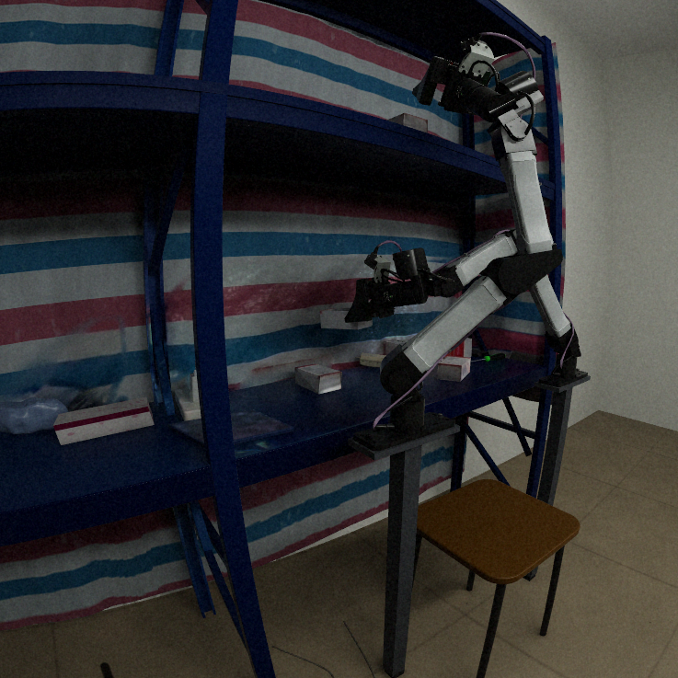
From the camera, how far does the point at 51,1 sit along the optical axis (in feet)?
2.14

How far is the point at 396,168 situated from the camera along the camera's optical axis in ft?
3.70

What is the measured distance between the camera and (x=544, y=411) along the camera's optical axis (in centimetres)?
134.1

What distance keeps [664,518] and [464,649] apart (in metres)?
1.19

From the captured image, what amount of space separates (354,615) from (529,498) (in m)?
0.65

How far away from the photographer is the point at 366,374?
125.2 centimetres

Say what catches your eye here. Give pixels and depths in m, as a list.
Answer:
- stool (482,521): 0.917 m
- white box (312,373): 1.092 m

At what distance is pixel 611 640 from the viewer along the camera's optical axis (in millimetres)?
843

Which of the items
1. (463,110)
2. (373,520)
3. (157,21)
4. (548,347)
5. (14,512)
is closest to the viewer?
(14,512)

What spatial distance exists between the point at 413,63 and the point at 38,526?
1698mm

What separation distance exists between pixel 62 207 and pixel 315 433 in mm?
772

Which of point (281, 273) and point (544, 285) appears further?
point (281, 273)

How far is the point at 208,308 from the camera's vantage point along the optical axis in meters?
0.63

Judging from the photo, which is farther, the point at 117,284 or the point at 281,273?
the point at 281,273

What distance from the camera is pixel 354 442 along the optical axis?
72.5cm

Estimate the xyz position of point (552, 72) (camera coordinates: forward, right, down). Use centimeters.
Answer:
(115.0, 72.0, -94.8)

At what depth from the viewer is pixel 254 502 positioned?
1.18m

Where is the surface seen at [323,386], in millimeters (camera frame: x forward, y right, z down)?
(1070, -40, 121)
